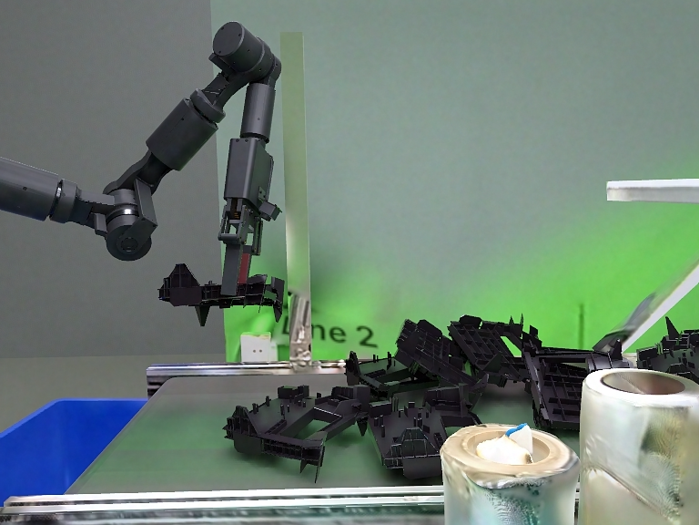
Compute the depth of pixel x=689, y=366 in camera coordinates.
roughly 999 millimetres
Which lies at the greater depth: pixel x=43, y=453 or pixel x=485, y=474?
pixel x=43, y=453
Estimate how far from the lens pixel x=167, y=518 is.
roughly 717 millimetres
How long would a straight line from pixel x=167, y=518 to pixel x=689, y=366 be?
roughly 810 millimetres
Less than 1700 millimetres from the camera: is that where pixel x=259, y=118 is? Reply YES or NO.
YES
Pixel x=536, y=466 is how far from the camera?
roughly 541 millimetres
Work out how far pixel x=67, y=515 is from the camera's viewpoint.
roughly 715 millimetres
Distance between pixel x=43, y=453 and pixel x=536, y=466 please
roughly 1333 millimetres
